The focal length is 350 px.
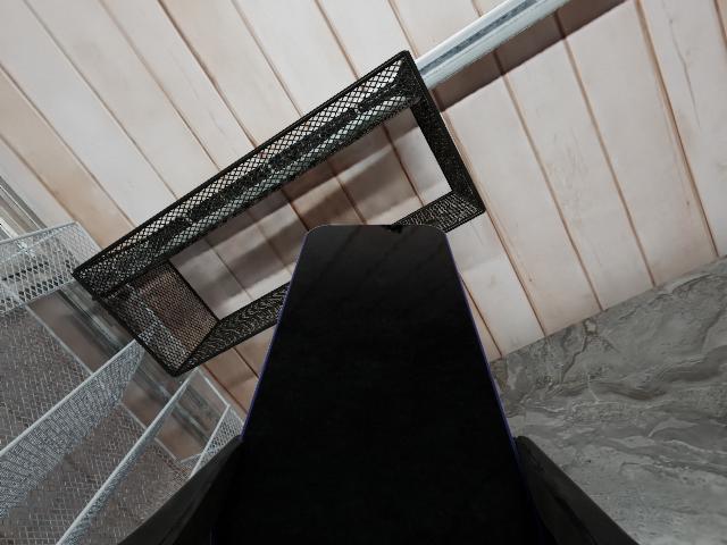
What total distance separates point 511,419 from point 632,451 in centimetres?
11.4

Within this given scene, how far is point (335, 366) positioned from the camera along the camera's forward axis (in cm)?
11.0

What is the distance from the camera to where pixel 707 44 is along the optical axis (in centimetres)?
37.0

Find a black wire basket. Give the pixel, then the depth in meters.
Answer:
(428, 109), 0.271 meters

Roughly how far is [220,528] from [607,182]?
1.634ft

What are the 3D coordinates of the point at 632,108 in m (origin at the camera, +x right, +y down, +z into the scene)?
(0.300, -0.183, 0.393)

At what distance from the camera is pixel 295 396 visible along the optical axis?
101mm

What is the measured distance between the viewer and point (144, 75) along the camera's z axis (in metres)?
0.387

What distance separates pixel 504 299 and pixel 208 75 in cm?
44.8

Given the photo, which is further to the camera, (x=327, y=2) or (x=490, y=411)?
(x=327, y=2)

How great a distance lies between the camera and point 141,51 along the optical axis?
380 mm

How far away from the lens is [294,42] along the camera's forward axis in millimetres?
378

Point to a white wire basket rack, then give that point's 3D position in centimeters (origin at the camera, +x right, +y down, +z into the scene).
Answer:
(101, 489), at (-18.9, 15.7, 25.4)

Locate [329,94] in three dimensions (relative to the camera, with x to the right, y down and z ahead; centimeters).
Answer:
(-3.8, -19.9, 39.4)

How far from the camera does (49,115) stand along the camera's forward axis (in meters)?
0.398

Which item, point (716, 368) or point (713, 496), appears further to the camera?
point (716, 368)

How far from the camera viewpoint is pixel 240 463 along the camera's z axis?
0.283ft

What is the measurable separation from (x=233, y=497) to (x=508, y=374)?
0.450m

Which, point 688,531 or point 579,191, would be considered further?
point 579,191
